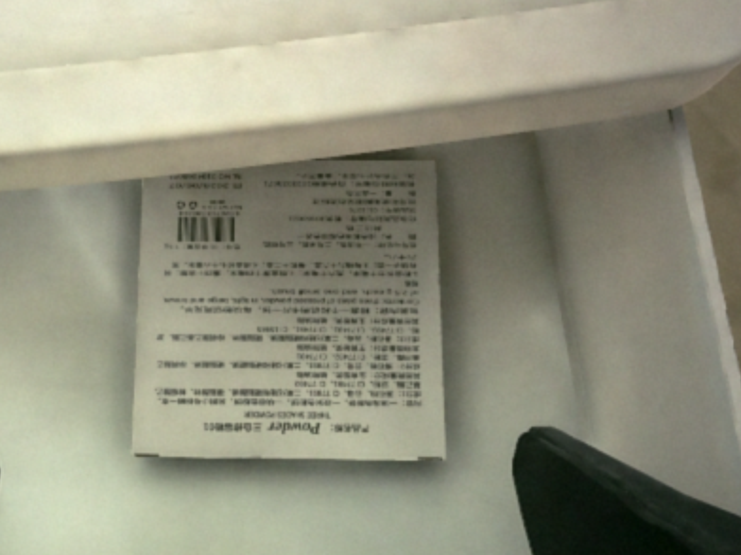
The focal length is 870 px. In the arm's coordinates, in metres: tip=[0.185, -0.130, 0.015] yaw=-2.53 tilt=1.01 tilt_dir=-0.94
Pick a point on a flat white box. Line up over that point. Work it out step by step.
Flat white box: pixel (297, 327)
Spot straight below the gripper: (267, 430)
Gap right in the image ≈ 0.007 m
Gap up in the image ≈ 0.026 m
Image right, in the arm's axes = (cos(yaw), sin(yaw)) = (cos(-2.53), sin(-2.53)) = (-0.819, -0.574)
Image up, in the arm's axes = (-sin(yaw), cos(yaw)) = (0.574, -0.819)
Move = gap right · image right + gap up · image up = 0.007 · (-0.819, -0.574) + 0.026 · (0.574, -0.819) = (0.009, -0.025) m
Goal = tip + move = (0.185, -0.130) + (0.009, -0.025) = (0.194, -0.155) m
Distance to move = √(0.009² + (-0.025)²) = 0.027 m
Lined up already (within 0.02 m)? 0.027 ≥ 0.02, so no
